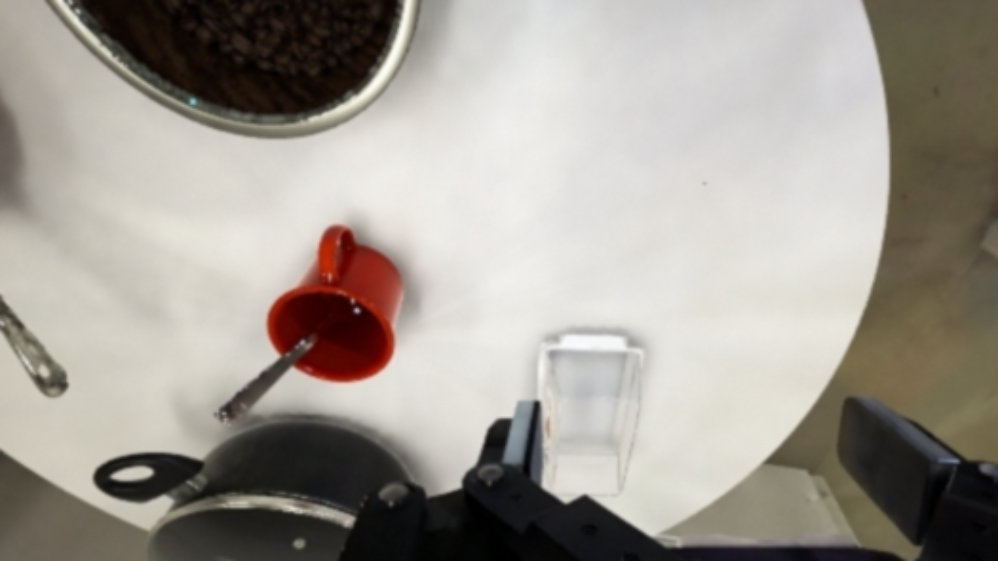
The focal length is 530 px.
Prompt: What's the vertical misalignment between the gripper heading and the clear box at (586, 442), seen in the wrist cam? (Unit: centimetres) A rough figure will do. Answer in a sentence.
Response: It's 17 cm down.

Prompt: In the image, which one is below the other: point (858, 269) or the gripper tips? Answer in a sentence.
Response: In the image, the gripper tips are below point (858, 269).

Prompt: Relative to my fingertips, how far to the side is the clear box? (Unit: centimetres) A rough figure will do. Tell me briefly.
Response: 2 cm to the left or so.

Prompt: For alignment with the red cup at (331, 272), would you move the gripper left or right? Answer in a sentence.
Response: I'm going with left.

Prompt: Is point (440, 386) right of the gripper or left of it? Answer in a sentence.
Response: That's left.

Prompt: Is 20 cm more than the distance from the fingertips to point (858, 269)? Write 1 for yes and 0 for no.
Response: 0

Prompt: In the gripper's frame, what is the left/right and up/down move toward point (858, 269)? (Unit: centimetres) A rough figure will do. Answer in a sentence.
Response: The gripper should go 23 cm to the right and 2 cm down.

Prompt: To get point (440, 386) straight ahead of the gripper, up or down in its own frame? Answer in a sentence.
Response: Shift down.

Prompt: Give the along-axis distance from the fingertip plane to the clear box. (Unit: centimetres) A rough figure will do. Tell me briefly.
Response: 29 cm in the pointing direction.

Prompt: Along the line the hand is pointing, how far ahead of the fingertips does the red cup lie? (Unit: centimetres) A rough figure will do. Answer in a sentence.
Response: That'd be 23 cm.

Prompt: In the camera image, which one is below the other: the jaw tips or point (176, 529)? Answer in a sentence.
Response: In the camera image, point (176, 529) is below the jaw tips.

